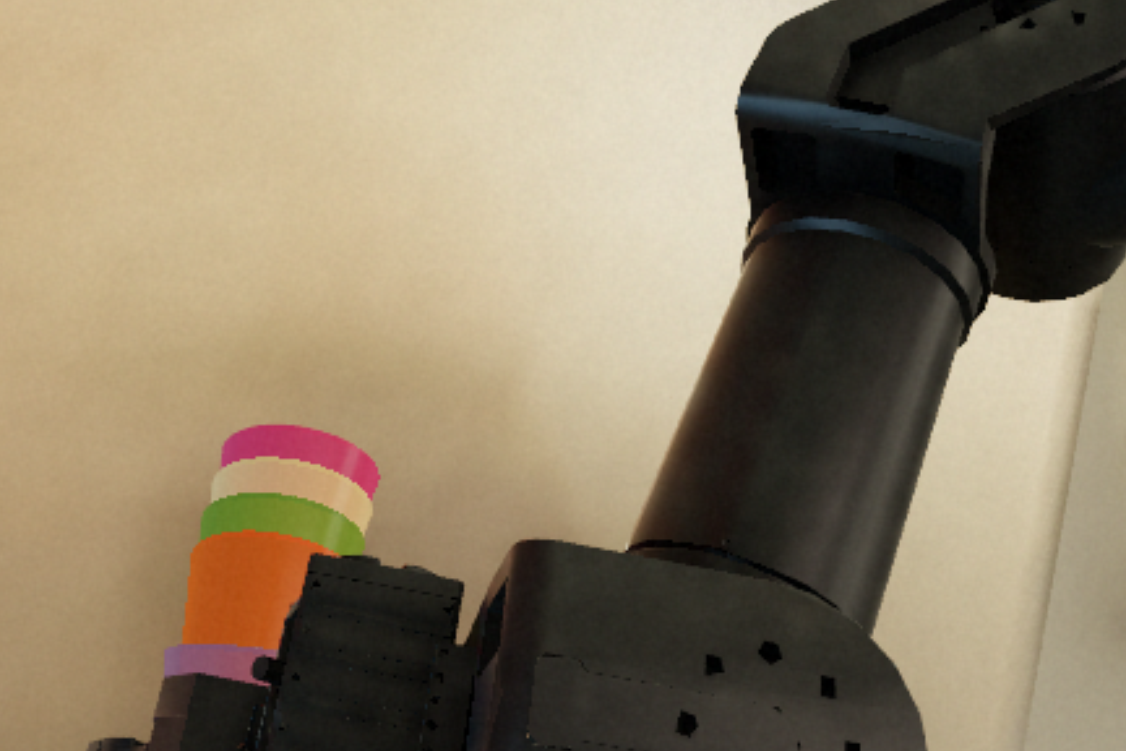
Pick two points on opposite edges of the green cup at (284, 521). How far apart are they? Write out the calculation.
Actual size ≈ 7.1 cm
Endpoints: (203, 514), (359, 528)
Size in pixels = √((359 − 203)² + (528 − 514)²) = 157 px
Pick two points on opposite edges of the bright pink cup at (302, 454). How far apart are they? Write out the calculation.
Actual size ≈ 7.3 cm
Endpoints: (228, 438), (377, 472)
Size in pixels = √((377 − 228)² + (472 − 438)²) = 153 px
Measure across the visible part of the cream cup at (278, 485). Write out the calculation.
Actual size ≈ 7.4 cm
Endpoints: (216, 472), (372, 507)
Size in pixels = √((372 − 216)² + (507 − 472)²) = 160 px
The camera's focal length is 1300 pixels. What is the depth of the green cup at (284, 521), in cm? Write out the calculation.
Distance = focal length × actual size / size in pixels = 1300 × 7.1 / 157 = 58.8 cm
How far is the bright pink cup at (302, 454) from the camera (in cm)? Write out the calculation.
Distance = focal length × actual size / size in pixels = 1300 × 7.3 / 153 = 62.0 cm
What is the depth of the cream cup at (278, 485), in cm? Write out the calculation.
Distance = focal length × actual size / size in pixels = 1300 × 7.4 / 160 = 60.1 cm
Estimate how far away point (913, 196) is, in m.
0.412
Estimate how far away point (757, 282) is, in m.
0.418
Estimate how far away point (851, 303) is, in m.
0.396
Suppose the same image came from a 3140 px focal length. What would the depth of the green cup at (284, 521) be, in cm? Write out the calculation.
Distance = focal length × actual size / size in pixels = 3140 × 7.1 / 157 = 142.0 cm
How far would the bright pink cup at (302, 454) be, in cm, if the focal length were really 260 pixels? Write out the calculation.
Distance = focal length × actual size / size in pixels = 260 × 7.3 / 153 = 12.4 cm
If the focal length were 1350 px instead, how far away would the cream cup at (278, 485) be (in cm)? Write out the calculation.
Distance = focal length × actual size / size in pixels = 1350 × 7.4 / 160 = 62.4 cm
